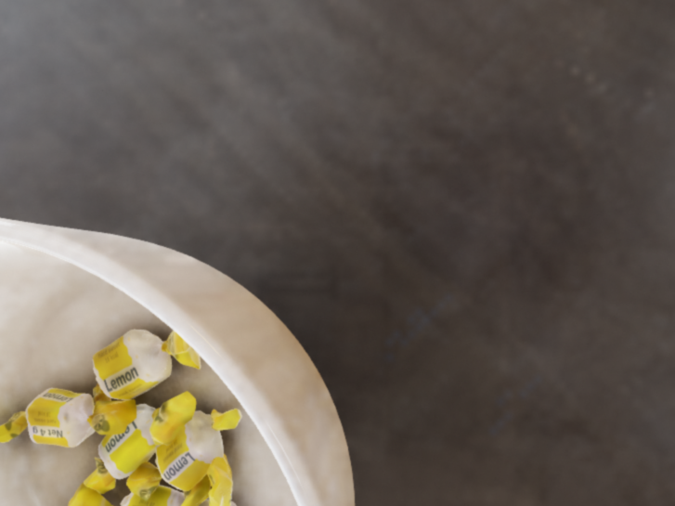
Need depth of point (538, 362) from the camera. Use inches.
Point (538, 362) sits about 9.2 inches away.
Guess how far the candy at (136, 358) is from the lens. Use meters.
Maybe 0.214 meters.
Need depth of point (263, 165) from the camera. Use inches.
I'd say 10.0 inches.
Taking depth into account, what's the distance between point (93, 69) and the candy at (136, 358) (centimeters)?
Best guess: 11.3 centimeters.
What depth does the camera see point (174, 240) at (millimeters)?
It's about 269 millimeters away.
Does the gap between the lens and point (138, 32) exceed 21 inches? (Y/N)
N.
